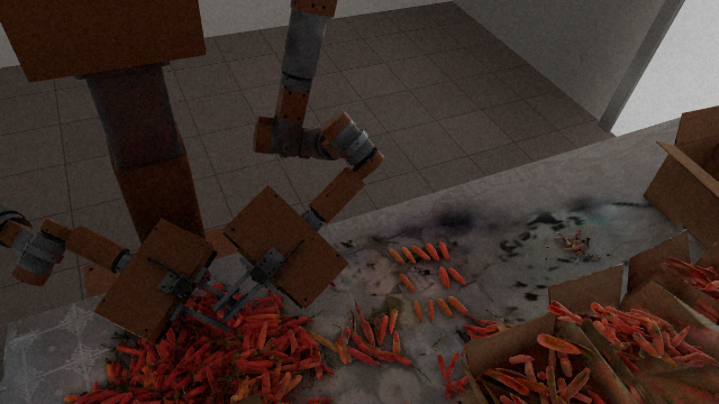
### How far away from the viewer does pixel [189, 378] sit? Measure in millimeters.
It's 816 millimetres away.

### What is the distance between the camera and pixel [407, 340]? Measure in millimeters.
931 millimetres from the camera.

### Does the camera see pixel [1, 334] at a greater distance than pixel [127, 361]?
Yes

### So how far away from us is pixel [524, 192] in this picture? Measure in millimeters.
Estimated at 1234 millimetres.

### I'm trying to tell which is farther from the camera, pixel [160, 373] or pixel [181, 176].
It would be pixel [181, 176].

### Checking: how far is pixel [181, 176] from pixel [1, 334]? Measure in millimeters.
approx 1130 millimetres

